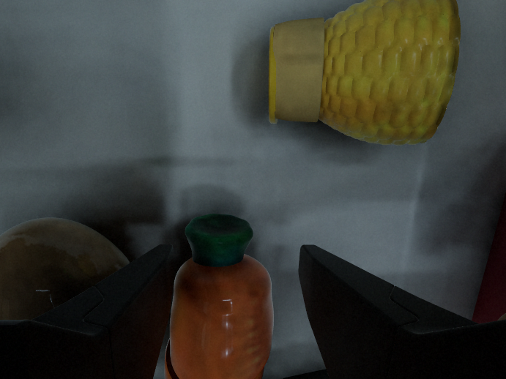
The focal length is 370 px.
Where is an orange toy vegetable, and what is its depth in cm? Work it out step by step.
Position in the image: (228, 323)
Endpoints: (172, 304), (272, 304)
Size in the image = 272 - 172 = 100 px
True size ≈ 3.1 cm
Distance from the camera = focal length * true size / size in the image = 370 * 3.1 / 100 = 11.5 cm
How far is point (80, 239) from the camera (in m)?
0.102
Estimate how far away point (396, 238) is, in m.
0.134
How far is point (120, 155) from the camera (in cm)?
12.0
